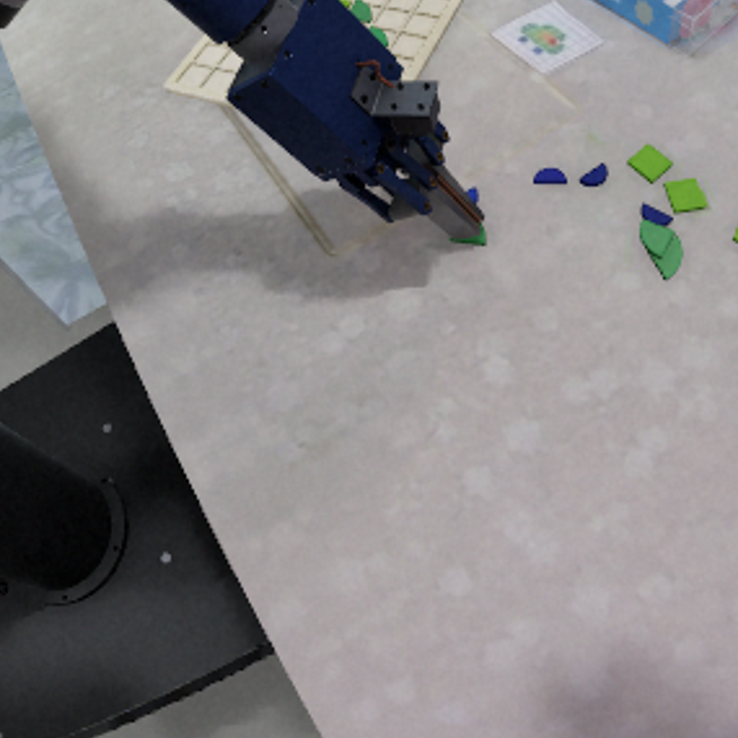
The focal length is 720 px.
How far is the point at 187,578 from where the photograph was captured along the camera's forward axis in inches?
31.08

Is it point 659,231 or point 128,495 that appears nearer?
point 659,231

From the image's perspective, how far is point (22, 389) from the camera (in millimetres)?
922

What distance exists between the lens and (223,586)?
2.563 feet

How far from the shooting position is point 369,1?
23.85 inches

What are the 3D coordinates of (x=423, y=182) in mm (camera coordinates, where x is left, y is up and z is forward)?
(-35, 112, 426)

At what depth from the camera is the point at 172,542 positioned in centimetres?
80.9

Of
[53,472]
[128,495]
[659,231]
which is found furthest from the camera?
[128,495]

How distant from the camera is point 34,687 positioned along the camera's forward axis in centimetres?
74.7

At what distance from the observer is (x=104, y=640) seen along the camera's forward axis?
2.514ft

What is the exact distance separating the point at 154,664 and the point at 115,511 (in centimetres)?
19.3

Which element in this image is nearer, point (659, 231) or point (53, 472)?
point (659, 231)

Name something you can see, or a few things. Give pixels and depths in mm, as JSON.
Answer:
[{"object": "small pattern card", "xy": [545, 37], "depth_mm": 556}]

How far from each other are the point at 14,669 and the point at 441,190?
745 millimetres

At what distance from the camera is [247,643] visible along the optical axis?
751 millimetres

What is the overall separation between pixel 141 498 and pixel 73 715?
28.4cm

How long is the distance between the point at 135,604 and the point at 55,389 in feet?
1.066

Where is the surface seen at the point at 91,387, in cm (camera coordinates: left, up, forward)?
(36.6, -3.2, 91.0)
